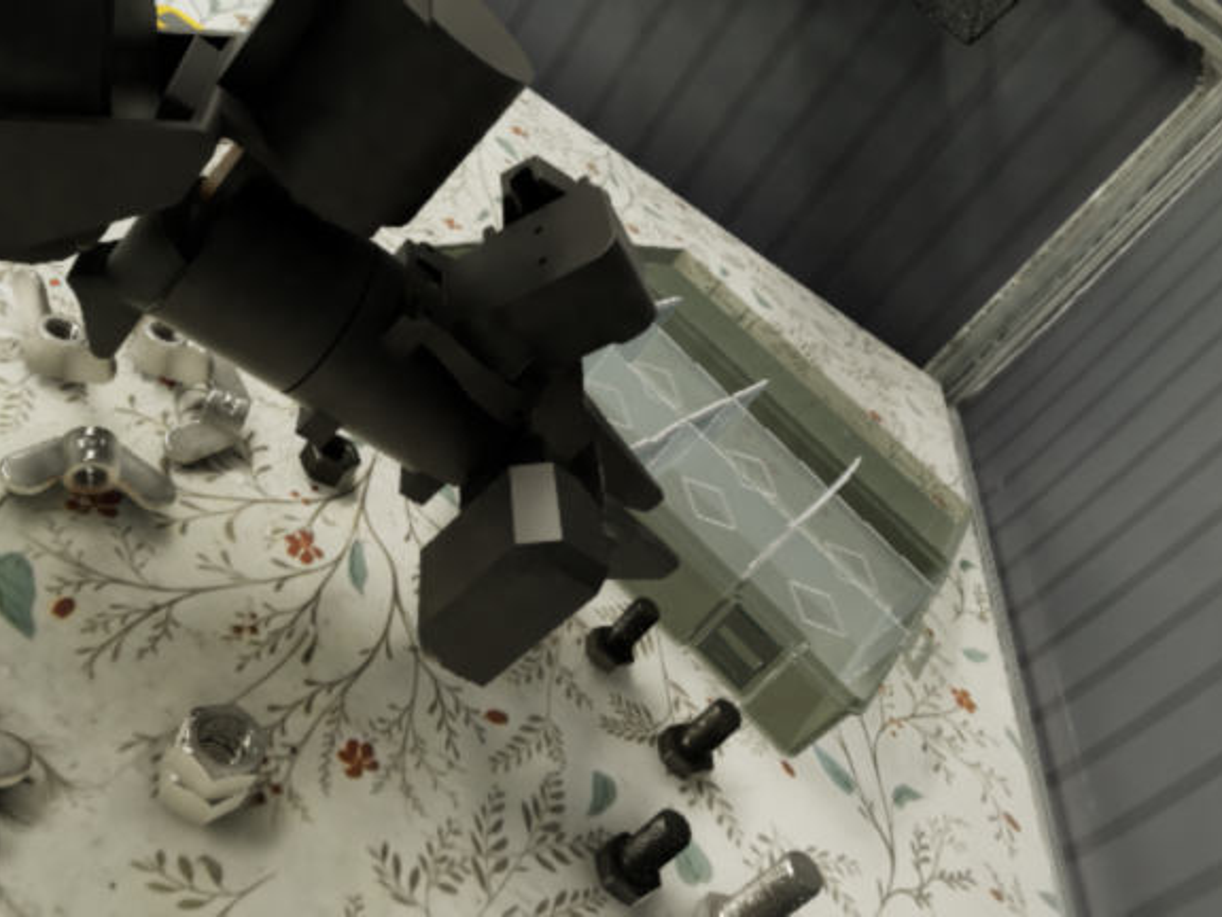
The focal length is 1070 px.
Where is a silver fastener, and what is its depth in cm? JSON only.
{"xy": [105, 455], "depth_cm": 35.6}
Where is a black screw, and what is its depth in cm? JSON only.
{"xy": [622, 879], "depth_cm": 36.0}
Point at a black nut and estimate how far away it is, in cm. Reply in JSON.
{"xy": [321, 470], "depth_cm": 42.9}
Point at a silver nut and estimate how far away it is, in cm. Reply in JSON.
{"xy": [177, 790], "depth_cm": 29.5}
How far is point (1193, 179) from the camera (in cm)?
94.1
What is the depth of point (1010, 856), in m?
0.518
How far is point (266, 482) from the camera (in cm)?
41.9
